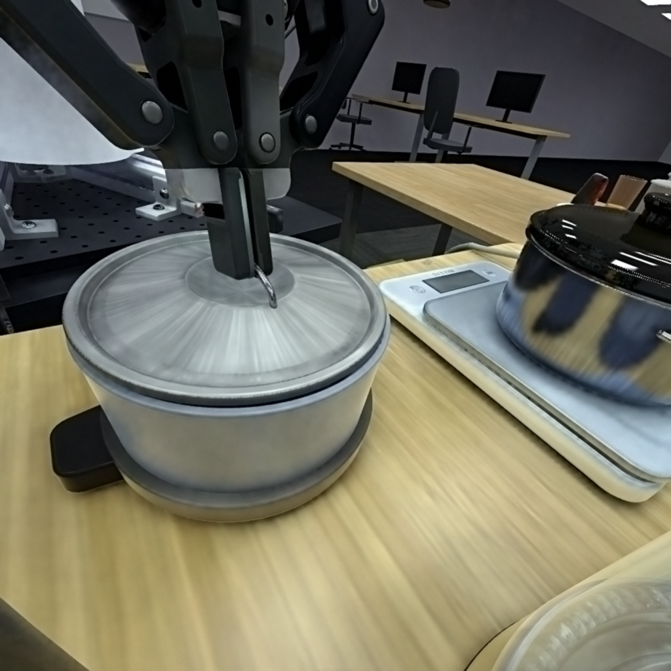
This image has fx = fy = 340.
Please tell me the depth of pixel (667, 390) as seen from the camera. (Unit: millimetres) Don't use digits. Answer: one hundred sixty-five millimetres
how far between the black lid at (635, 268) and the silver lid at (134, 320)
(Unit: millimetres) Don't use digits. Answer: two hundred one millimetres
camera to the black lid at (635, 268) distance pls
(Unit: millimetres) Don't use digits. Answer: one hundred forty-seven millimetres
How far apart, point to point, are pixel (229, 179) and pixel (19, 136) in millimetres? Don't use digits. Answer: three hundred sixty millimetres
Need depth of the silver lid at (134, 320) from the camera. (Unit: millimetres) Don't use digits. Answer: one hundred seventeen millimetres
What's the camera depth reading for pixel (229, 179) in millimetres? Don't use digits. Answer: one hundred ten millimetres
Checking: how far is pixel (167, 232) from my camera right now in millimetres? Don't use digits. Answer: three hundred eighty-three millimetres
